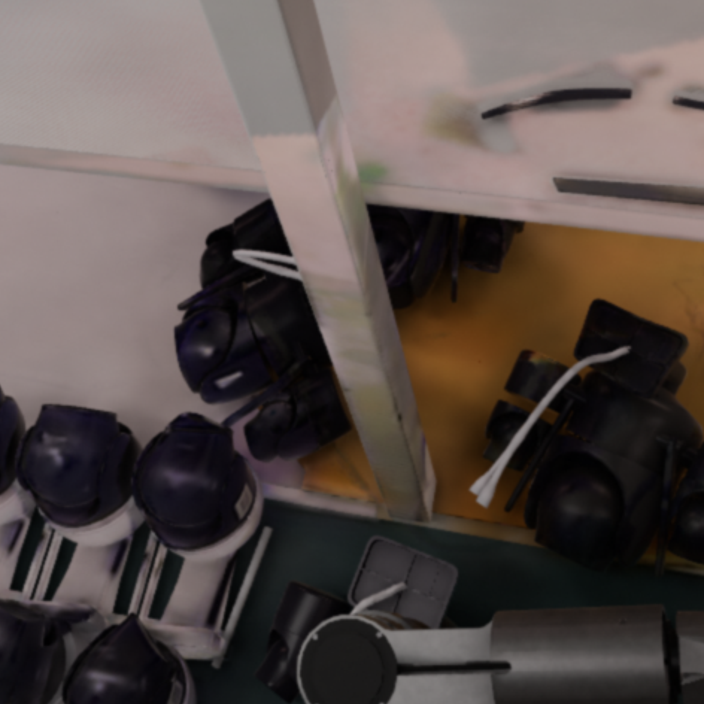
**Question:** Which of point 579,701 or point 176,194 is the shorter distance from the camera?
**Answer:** point 579,701

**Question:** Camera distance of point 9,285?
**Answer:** 123.1cm

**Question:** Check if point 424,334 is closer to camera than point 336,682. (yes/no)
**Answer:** no

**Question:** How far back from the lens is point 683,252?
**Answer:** 111.9cm

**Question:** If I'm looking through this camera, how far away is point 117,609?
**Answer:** 106.2cm

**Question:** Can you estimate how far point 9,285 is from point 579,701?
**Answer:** 82.7cm

